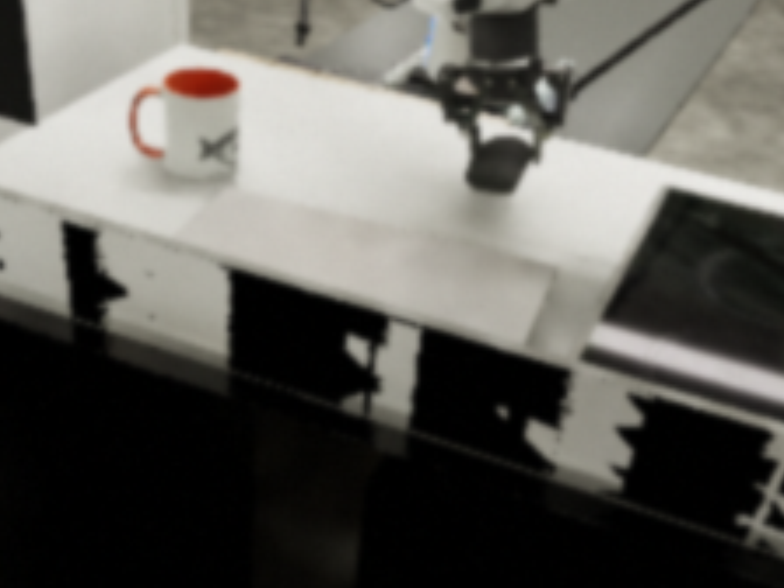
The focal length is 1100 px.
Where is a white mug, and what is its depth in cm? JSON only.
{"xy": [211, 148], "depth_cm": 117.3}
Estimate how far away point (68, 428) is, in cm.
109.0
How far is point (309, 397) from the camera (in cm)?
91.4
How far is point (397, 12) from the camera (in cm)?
209.3
